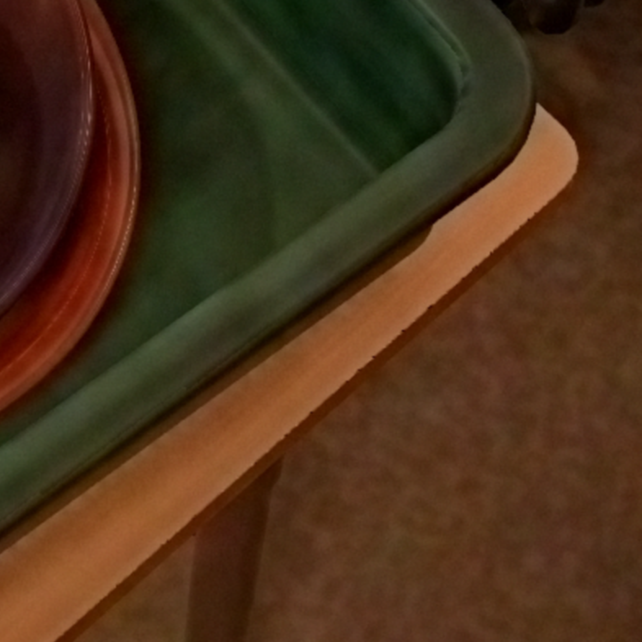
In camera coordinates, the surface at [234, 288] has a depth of 726 mm.
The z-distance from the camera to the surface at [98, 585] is 781 mm.
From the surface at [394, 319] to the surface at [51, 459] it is 129 mm.
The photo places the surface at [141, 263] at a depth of 808 mm.
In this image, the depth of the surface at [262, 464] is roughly 801 mm.
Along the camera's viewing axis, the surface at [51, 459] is 709 mm out.
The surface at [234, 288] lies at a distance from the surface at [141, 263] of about 85 mm.
